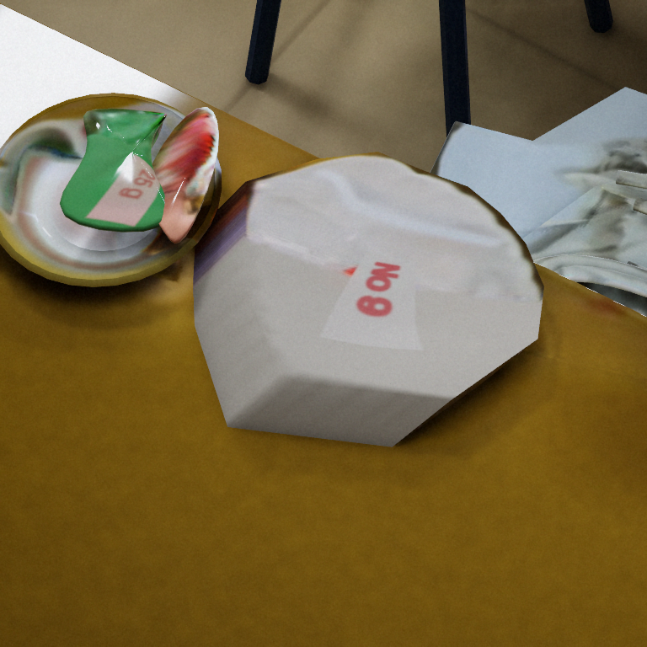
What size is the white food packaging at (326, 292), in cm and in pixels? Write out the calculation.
Real span ≈ 22.9 cm
Edges: (193, 276), (539, 318)
Span in the image = √((539 − 193)² + (318 − 276)²) = 349 px
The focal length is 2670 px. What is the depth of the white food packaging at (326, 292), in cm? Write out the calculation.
Depth = focal length × real span ÷ span in the image = 2670 × 22.9 ÷ 349 = 175.2 cm
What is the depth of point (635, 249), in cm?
218.3
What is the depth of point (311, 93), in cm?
286.2
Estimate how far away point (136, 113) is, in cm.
176.5
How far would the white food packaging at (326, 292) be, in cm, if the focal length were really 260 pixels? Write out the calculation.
Depth = focal length × real span ÷ span in the image = 260 × 22.9 ÷ 349 = 17.1 cm
